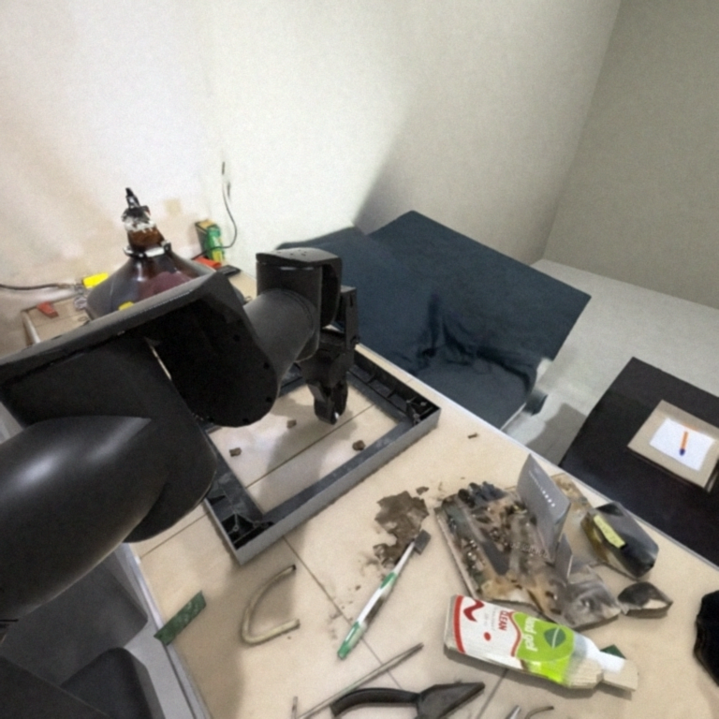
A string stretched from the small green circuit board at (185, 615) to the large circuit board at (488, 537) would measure 0.39 m.
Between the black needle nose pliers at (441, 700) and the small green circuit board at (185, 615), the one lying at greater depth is the small green circuit board.
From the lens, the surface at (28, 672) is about 0.58 m away.
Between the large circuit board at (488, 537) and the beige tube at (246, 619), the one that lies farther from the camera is the large circuit board.
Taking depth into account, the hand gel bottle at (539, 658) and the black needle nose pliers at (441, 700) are 0.11 m apart.
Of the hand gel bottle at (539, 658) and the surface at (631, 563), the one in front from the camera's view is the hand gel bottle at (539, 658).
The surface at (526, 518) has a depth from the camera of 0.52 m.
